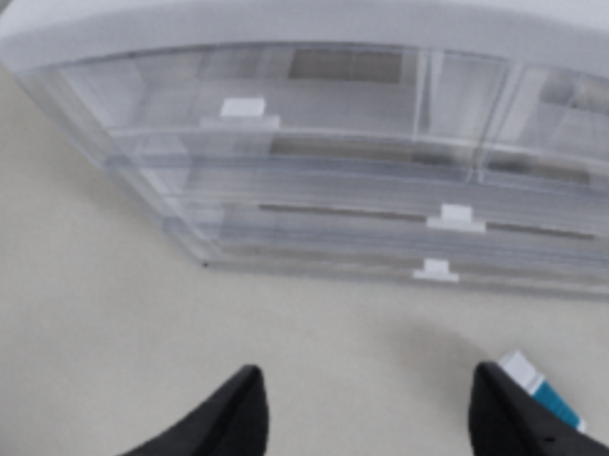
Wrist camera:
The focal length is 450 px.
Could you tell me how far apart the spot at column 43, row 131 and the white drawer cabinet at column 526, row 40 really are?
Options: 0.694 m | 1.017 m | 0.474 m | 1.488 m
0.474 m
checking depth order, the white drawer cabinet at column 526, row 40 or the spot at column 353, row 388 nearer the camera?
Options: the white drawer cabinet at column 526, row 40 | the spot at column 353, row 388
the white drawer cabinet at column 526, row 40
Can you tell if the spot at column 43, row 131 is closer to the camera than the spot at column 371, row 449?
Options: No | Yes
No
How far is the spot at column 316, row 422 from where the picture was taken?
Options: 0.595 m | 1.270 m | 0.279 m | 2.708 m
0.279 m
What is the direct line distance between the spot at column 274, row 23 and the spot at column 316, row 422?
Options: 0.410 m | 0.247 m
0.247 m
